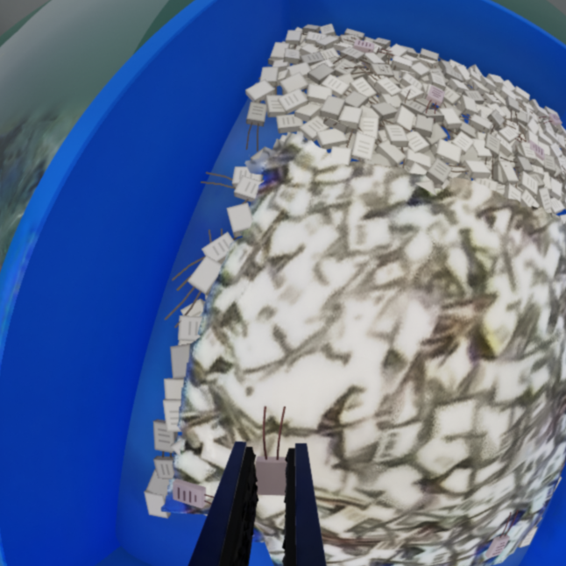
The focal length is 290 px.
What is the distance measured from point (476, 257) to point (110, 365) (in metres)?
0.17

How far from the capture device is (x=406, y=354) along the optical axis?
0.329 feet

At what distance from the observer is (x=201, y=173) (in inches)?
5.45

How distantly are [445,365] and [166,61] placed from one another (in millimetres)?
158

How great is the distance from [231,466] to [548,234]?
197 millimetres

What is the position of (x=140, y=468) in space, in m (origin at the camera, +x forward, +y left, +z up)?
(0.114, 0.072, -0.093)

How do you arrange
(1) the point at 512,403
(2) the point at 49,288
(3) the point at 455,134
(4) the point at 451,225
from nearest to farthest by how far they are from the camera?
1. (2) the point at 49,288
2. (1) the point at 512,403
3. (4) the point at 451,225
4. (3) the point at 455,134

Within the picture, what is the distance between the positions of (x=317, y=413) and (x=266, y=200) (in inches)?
3.81

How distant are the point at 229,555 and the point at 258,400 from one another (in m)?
0.07

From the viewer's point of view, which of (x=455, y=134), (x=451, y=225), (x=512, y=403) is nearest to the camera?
(x=512, y=403)

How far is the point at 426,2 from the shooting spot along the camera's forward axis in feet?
0.39

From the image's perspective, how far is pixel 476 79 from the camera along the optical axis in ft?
0.50

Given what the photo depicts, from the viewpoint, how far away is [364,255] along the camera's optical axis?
117 mm

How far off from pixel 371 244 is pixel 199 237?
8.1 centimetres

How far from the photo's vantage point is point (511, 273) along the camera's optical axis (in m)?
0.11

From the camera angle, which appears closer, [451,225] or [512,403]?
[512,403]

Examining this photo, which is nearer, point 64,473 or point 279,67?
point 64,473

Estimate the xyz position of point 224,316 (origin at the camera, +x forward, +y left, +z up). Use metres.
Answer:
(0.117, 0.024, -0.014)

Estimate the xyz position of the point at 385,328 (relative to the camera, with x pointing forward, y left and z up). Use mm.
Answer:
(105, -38, -18)

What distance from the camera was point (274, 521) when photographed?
9.6 cm

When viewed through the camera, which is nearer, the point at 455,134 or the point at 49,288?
the point at 49,288

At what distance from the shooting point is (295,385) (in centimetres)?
10.4

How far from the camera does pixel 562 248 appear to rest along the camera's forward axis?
0.401ft
